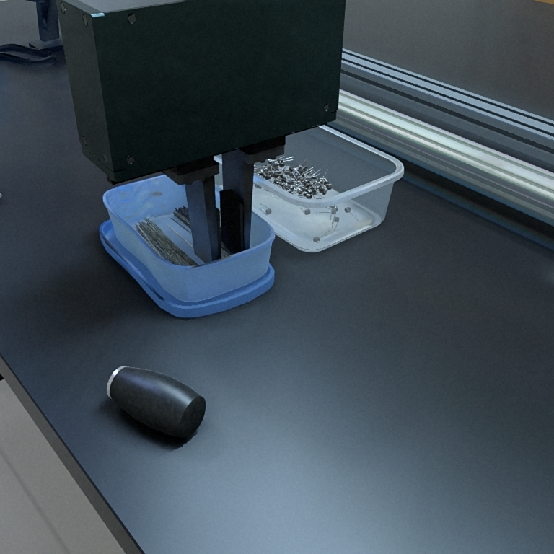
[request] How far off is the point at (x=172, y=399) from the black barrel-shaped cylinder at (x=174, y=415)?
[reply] 0.3 inches
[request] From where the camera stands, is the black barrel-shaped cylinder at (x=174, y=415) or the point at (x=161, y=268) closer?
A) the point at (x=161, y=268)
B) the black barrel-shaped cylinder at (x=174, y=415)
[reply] B
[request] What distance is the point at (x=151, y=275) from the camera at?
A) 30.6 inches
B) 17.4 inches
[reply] B
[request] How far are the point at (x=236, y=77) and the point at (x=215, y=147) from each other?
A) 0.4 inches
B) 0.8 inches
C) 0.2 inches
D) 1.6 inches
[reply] D
